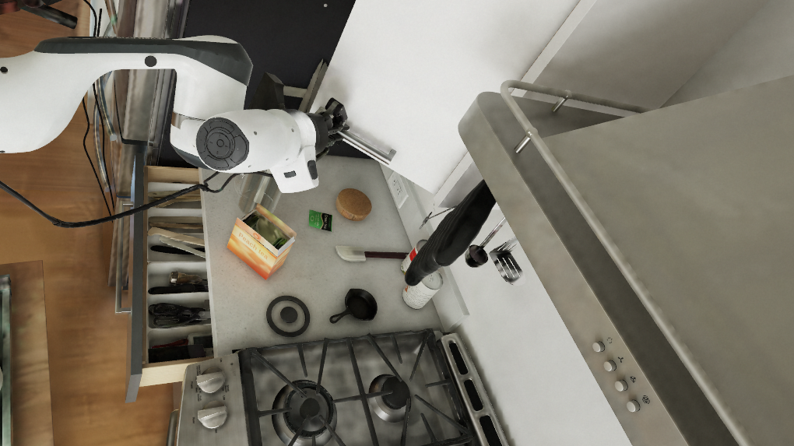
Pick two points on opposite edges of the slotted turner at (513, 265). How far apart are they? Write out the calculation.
Actual size ≈ 9.5 cm
Edges: (501, 244), (524, 284)
Size in the image = √((524 − 501)² + (284 − 244)²) = 46 px
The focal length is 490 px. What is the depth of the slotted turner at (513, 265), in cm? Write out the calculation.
Depth = focal length × actual size / size in the image = 490 × 9.5 / 46 = 101.2 cm
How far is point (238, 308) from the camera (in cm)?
118.5
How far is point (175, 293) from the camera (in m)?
1.266
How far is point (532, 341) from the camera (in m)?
1.132
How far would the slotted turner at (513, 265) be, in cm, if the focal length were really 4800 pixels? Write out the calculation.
Depth = focal length × actual size / size in the image = 4800 × 9.5 / 46 = 991.3 cm
